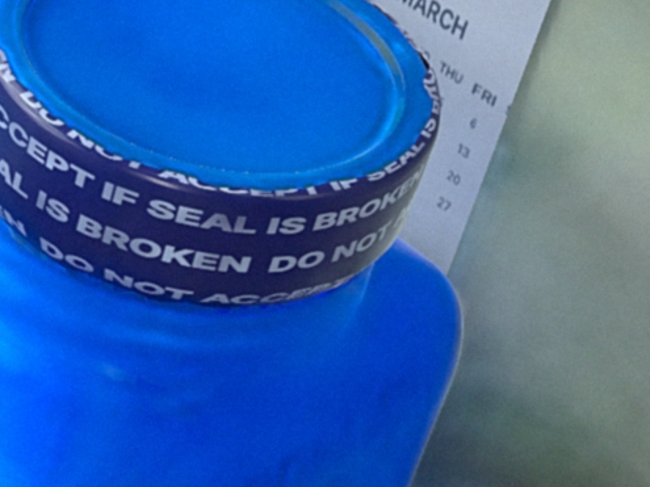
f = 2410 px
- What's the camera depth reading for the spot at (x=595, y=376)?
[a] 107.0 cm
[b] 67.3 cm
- b
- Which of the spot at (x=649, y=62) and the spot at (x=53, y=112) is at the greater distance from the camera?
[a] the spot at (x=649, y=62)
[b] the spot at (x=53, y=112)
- a
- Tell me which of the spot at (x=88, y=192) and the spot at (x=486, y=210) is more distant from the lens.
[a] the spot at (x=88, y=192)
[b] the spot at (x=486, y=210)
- b
